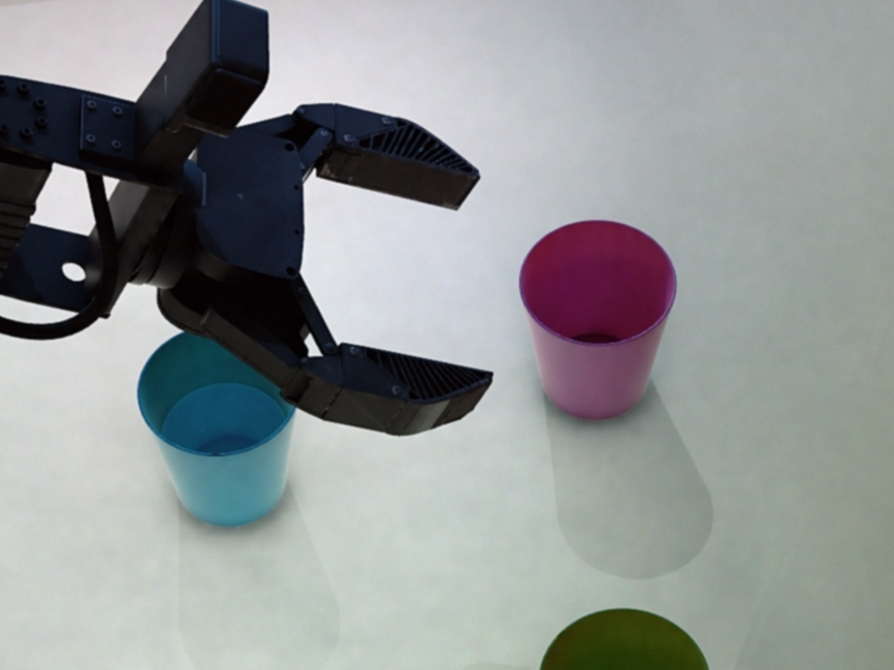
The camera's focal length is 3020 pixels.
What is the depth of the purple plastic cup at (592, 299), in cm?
152.6
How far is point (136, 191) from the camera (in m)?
1.255
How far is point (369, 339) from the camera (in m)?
1.526
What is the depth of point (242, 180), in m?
1.279
